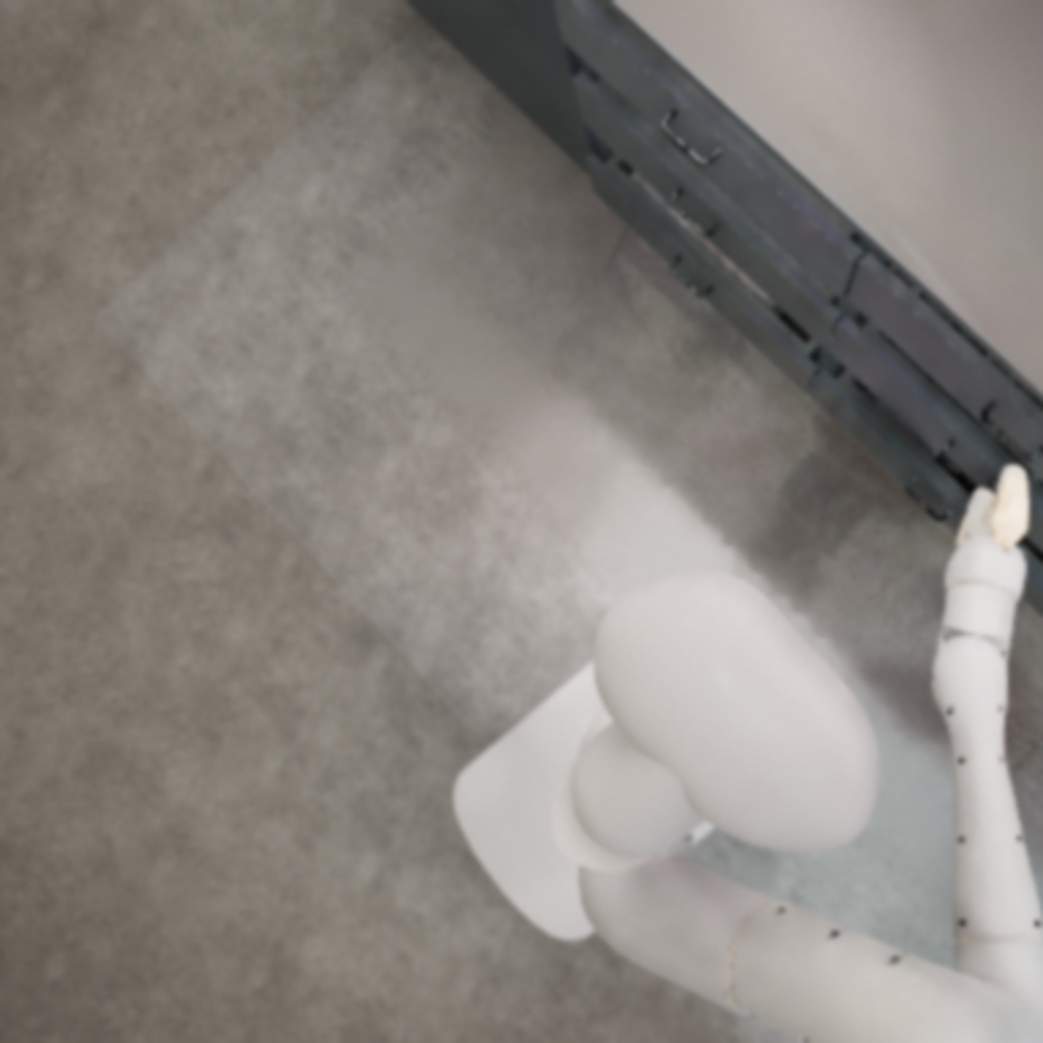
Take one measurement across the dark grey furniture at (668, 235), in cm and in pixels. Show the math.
True size ~ 59.9 cm
Edges: (585, 157), (816, 374)
Size in pixels = sqrt((816 - 585)**2 + (374 - 157)**2) = 317 px
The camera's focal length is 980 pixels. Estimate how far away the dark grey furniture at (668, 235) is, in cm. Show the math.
Depth = focal length * true size / size in pixels = 980 * 59.9 / 317 = 185.2 cm
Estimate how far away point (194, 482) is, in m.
2.057
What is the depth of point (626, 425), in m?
2.026
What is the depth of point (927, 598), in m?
1.942
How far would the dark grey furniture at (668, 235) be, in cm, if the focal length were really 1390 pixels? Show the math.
Depth = focal length * true size / size in pixels = 1390 * 59.9 / 317 = 262.7 cm
